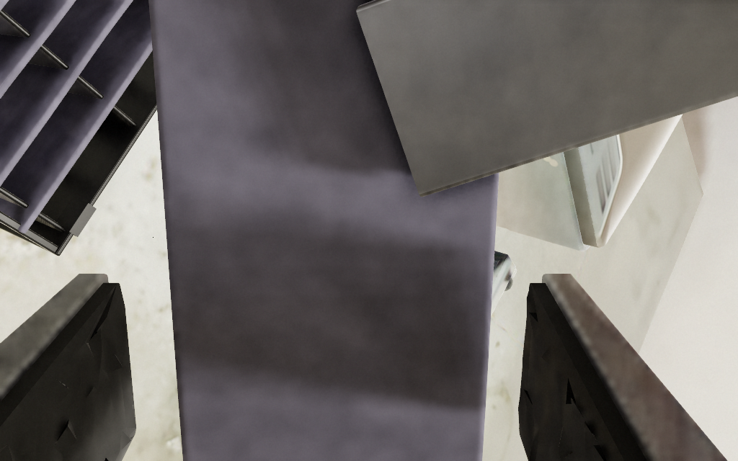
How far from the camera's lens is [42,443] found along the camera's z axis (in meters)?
0.079

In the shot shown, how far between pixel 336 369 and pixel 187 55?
0.163 ft

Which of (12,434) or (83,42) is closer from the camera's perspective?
(12,434)

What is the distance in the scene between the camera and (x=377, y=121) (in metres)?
0.103

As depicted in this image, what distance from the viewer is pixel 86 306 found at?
96mm

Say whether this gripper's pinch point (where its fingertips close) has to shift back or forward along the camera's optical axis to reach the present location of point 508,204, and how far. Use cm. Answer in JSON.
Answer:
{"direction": "forward", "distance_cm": 23.4}

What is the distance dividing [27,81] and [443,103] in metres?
0.220

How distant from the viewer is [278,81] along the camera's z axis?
10.1 centimetres

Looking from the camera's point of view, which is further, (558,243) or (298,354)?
(558,243)

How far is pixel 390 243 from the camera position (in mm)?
108

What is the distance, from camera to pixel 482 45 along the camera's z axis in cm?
9.3

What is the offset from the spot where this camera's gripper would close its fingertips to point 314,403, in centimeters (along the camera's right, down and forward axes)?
(-0.2, 0.8, 0.7)

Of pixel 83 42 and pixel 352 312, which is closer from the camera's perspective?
pixel 352 312

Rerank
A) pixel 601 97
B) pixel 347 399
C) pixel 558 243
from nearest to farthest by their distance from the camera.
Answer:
pixel 601 97
pixel 347 399
pixel 558 243

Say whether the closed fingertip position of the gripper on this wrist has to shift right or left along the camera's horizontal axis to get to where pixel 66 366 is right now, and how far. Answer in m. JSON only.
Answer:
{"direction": "left", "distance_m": 0.028}

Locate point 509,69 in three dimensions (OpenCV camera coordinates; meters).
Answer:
(0.017, -0.020, 0.094)

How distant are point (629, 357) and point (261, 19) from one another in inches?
2.41

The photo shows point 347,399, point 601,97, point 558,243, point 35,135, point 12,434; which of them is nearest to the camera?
point 12,434

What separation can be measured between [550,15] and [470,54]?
0.41 inches

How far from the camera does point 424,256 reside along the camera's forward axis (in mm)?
109

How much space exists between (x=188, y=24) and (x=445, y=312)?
0.053 metres

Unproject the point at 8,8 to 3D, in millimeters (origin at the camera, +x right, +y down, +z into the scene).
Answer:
(-127, -78, 268)

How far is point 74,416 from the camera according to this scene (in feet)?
0.287

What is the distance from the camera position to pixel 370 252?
4.27 inches

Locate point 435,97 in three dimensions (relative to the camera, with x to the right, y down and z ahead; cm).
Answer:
(0.8, -1.7, 9.5)

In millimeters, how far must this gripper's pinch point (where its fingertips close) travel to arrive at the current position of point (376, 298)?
11

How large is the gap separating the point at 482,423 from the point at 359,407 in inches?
0.75
